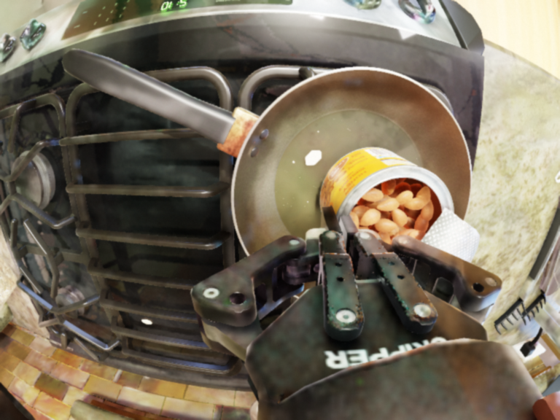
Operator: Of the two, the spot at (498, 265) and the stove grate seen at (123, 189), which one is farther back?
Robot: The spot at (498, 265)
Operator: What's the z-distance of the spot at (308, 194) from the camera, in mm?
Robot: 231 mm
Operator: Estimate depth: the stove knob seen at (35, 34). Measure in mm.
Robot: 204 mm
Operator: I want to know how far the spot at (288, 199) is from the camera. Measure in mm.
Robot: 233 mm
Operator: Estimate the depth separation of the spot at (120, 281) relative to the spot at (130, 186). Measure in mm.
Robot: 126 mm
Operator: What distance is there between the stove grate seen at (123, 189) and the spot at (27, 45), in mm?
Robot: 310 mm
